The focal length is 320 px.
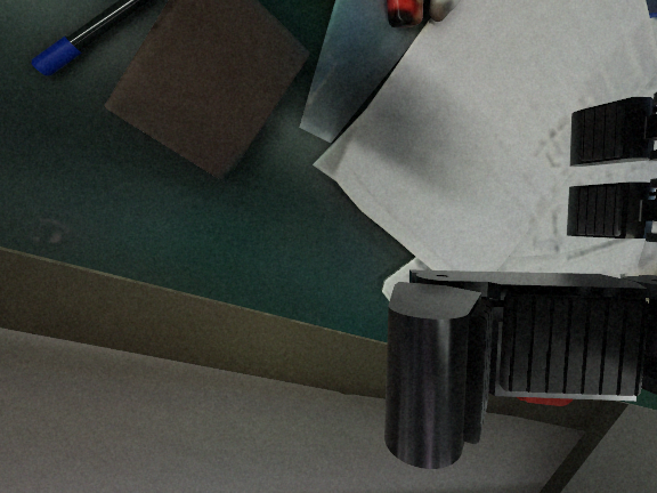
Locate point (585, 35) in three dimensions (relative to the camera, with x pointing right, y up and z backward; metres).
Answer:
(0.219, 0.179, -0.254)

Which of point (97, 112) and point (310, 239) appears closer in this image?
point (97, 112)

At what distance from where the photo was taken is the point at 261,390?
1211mm

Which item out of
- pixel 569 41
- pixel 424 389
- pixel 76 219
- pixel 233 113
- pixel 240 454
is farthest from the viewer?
pixel 240 454

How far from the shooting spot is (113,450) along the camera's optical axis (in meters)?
1.120

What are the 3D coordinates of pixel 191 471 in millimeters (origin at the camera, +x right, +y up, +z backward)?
(-497, -832, -1253)

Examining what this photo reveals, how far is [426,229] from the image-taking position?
0.892 feet

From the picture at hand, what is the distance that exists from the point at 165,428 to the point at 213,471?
0.305 metres

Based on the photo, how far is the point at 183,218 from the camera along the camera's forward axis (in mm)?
239

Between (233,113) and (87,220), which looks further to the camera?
(87,220)

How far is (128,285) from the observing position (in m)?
0.942

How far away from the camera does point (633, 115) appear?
111 mm

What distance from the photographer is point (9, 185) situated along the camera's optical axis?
20.6 cm

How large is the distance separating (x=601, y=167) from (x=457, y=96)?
19.3 centimetres

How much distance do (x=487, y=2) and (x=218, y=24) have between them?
0.190 meters

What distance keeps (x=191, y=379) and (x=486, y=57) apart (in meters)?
1.185

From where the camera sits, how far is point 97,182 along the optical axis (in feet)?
0.711
